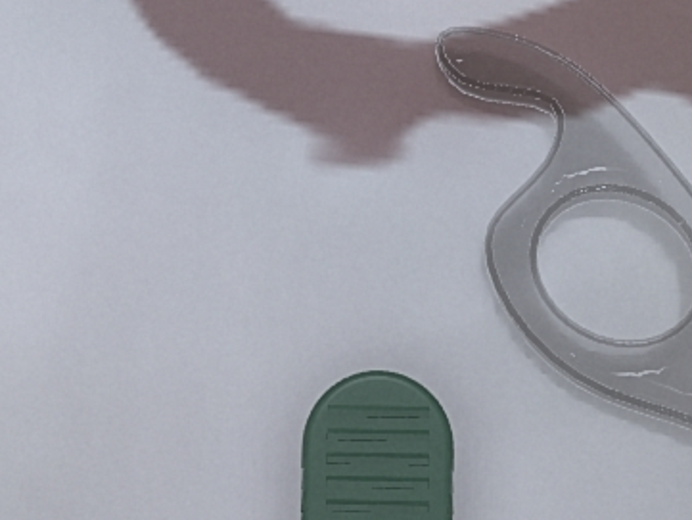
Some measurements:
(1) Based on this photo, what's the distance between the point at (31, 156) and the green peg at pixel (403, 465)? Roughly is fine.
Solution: around 0.06 m
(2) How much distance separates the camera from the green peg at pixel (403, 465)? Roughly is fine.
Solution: around 0.09 m
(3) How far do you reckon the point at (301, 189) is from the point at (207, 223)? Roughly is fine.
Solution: around 0.01 m
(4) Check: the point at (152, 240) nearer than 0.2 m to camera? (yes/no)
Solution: yes
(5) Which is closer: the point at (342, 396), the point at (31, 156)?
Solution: the point at (342, 396)
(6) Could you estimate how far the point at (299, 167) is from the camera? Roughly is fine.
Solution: around 0.12 m
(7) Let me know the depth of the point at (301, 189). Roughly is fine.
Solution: around 0.12 m
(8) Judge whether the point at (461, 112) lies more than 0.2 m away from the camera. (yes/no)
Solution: no
